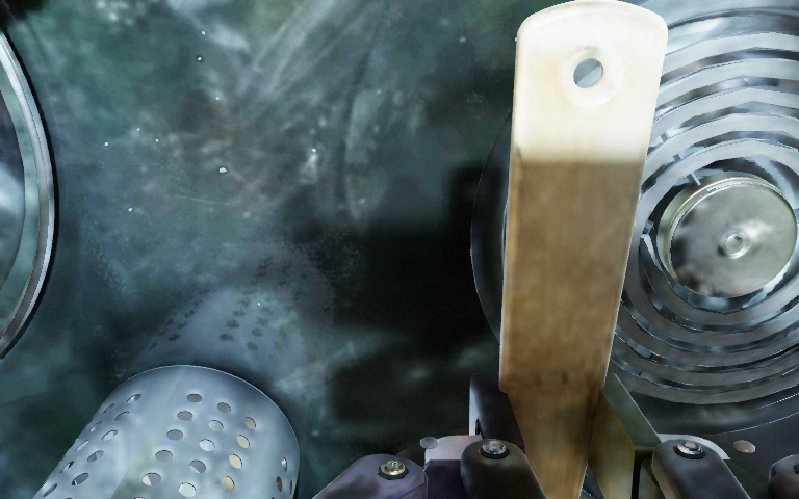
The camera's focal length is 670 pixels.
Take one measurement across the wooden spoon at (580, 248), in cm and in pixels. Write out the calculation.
Physical size ≈ 2.6 cm
Endpoints: (505, 236), (628, 257)
Apparent size = √((628 − 505)² + (257 − 236)²) = 125 px
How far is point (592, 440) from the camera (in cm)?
15.7
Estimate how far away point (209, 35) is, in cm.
30.3
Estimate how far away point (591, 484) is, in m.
0.407
